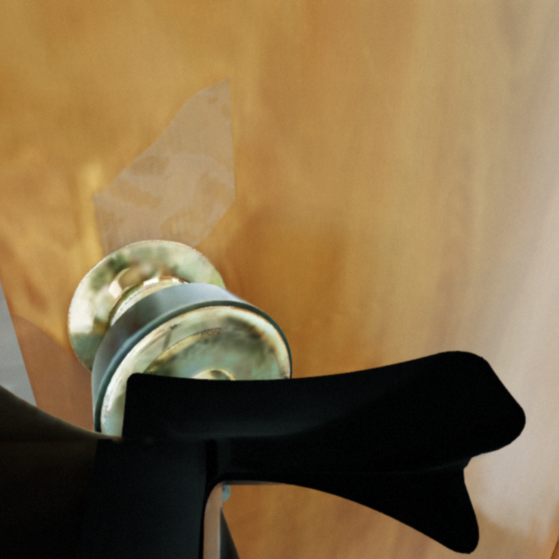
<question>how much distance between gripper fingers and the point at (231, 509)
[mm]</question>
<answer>140mm</answer>
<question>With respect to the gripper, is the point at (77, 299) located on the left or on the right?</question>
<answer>left</answer>
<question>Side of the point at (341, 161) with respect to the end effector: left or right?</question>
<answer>right</answer>
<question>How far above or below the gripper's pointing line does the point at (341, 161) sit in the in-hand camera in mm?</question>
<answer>84mm up</answer>
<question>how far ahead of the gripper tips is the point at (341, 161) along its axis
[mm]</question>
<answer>102mm</answer>
